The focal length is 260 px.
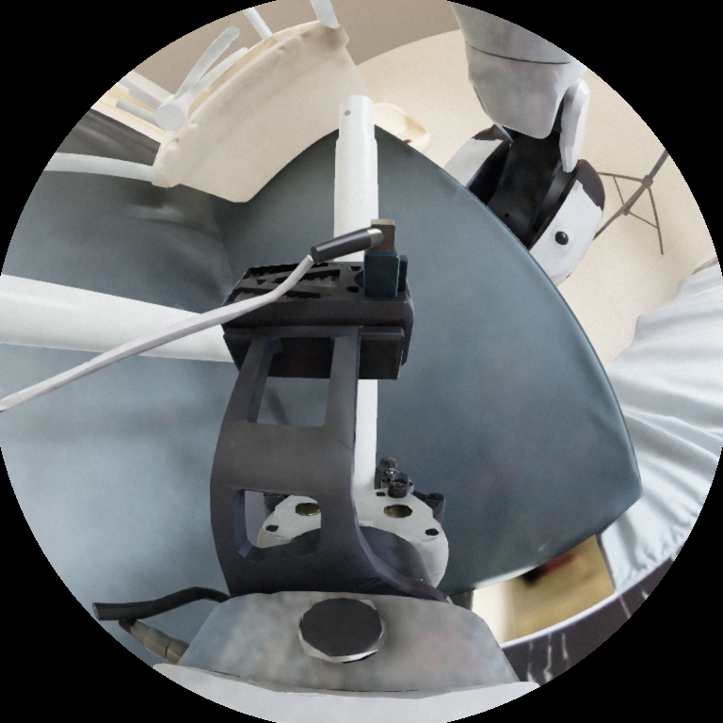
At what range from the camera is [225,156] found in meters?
0.311

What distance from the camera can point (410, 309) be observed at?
7.7 cm

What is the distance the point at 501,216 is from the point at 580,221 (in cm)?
29.7

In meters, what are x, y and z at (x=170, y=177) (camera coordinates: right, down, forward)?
(-0.329, -0.318, 0.271)

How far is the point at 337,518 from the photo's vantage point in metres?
0.044

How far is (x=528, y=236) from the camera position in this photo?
2.606ft

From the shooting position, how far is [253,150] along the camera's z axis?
333 mm

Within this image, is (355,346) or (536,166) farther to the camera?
(536,166)

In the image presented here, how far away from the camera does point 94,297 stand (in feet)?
0.207

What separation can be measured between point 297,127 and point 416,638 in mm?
595

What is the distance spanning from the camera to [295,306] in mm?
76

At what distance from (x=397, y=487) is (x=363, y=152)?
18.5cm

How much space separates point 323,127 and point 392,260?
0.536m

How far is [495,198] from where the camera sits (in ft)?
2.330

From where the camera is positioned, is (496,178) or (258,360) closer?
(258,360)

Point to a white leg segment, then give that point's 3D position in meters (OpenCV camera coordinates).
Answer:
(361, 205), at (0.000, -0.088, 0.126)

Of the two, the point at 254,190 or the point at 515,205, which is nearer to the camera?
the point at 254,190

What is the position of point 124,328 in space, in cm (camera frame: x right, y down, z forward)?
(-10.3, -1.5, 7.7)
